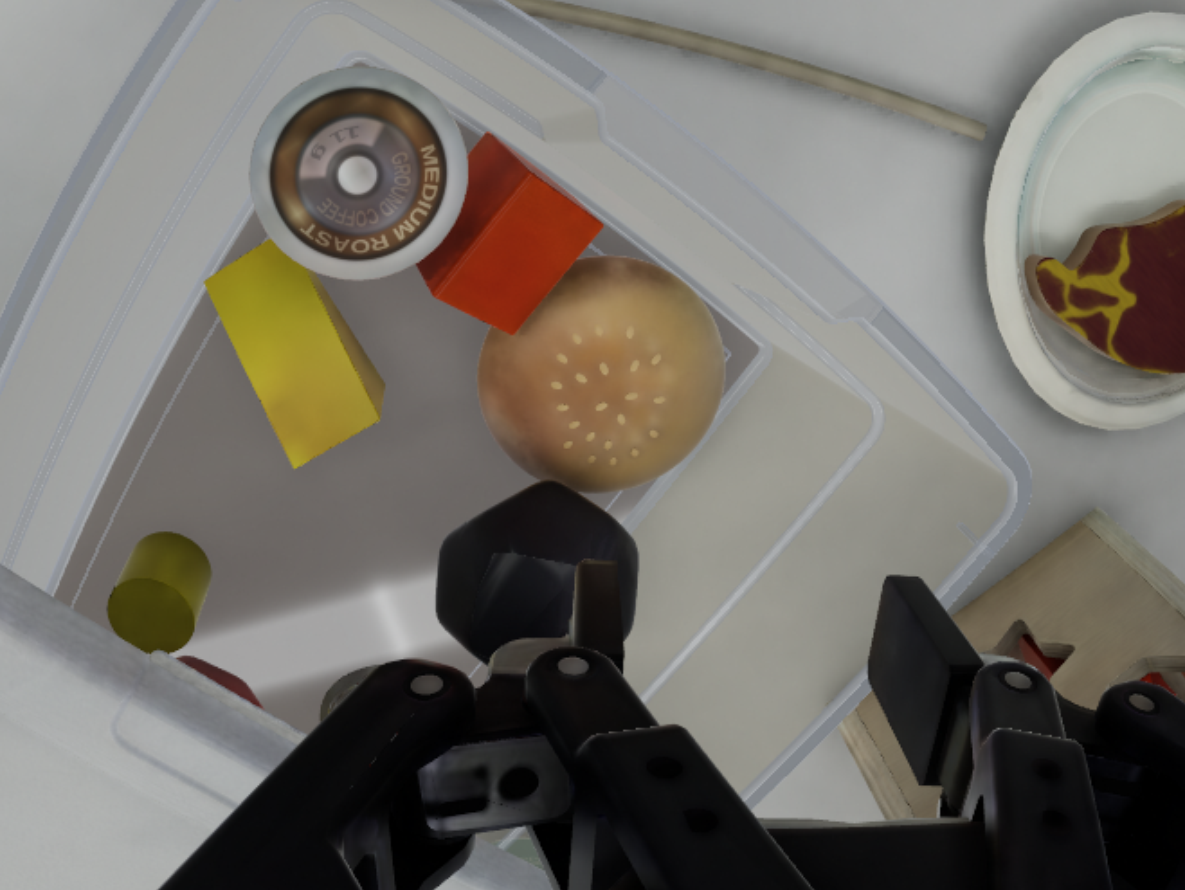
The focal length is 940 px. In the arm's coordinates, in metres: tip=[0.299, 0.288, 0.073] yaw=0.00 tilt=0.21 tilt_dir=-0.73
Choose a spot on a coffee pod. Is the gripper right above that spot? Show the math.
Coffee pod: pixel (357, 157)
Where the gripper would land: (632, 387)
Error right in the picture: about -0.073 m
Error up in the picture: about 0.067 m
Picture right, in the arm's axes = (cos(yaw), sin(yaw)) = (cos(0.00), sin(0.00)) = (1.000, 0.000)
Picture up, in the arm's axes = (-sin(yaw), cos(yaw)) = (0.000, 1.000)
Move = error right * picture right + error up * picture up = -0.073 * (1.000, 0.000) + 0.067 * (0.000, 1.000) = (-0.073, 0.067) m
Goal = tip + move = (0.299, 0.288) + (-0.073, 0.067) = (0.226, 0.355) m
Distance to move = sqrt((-0.073)^2 + 0.067^2) = 0.099 m
Lined up (within 0.02 m)? 0.099 >= 0.02, so no
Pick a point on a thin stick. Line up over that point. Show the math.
Thin stick: pixel (768, 60)
Where the gripper would land: (632, 387)
Error right in the picture: about 0.037 m
Error up in the picture: about 0.095 m
Picture right, in the arm's axes = (cos(yaw), sin(yaw)) = (cos(0.00), sin(0.00)) = (1.000, 0.000)
Picture up, in the arm's axes = (-sin(yaw), cos(yaw)) = (0.000, 1.000)
Move = error right * picture right + error up * picture up = 0.037 * (1.000, 0.000) + 0.095 * (0.000, 1.000) = (0.037, 0.095) m
Goal = tip + move = (0.299, 0.288) + (0.037, 0.095) = (0.336, 0.383) m
Distance to move = sqrt(0.037^2 + 0.095^2) = 0.102 m
Lined up to begin with (within 0.02 m)? 0.102 >= 0.02, so no
